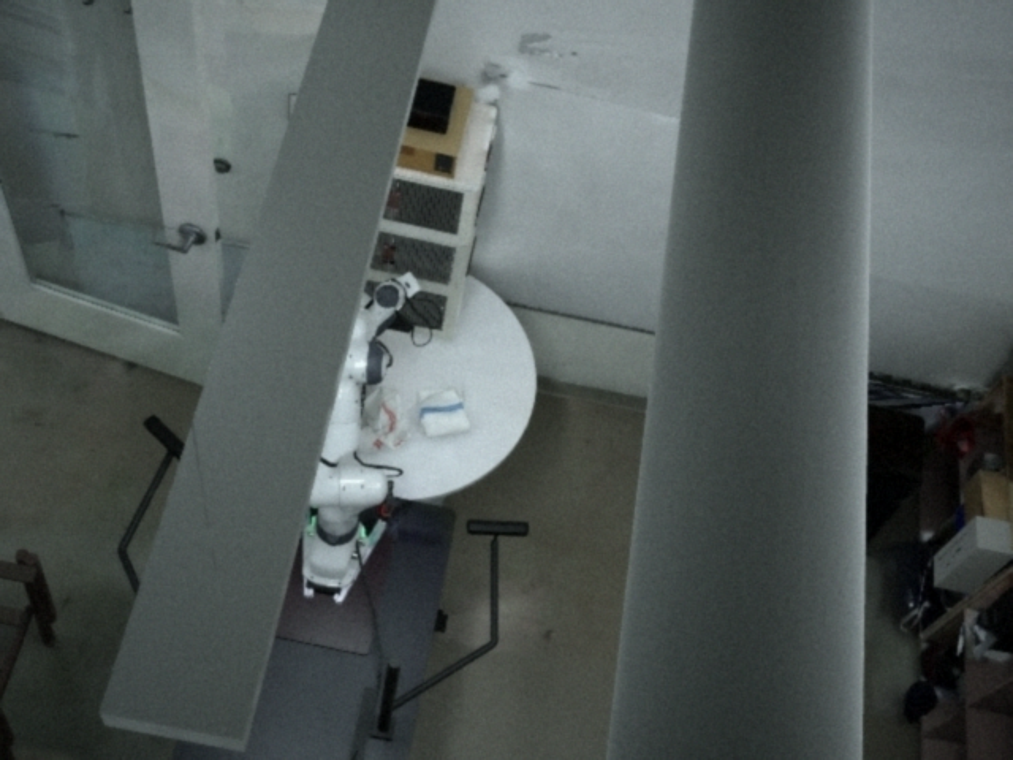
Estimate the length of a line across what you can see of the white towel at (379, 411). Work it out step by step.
Actual size ≈ 17.5 cm
Edges: (375, 389), (385, 444)
Size in the image = √((385 − 375)² + (444 − 389)²) = 56 px
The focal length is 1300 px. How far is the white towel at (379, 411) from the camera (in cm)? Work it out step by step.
Distance = focal length × actual size ÷ size in the image = 1300 × 17.5 ÷ 56 = 406.2 cm
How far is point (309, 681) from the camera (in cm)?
358.2
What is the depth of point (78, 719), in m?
4.252
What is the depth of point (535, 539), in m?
4.787
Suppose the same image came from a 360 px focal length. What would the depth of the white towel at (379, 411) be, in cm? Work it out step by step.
Distance = focal length × actual size ÷ size in the image = 360 × 17.5 ÷ 56 = 112.5 cm
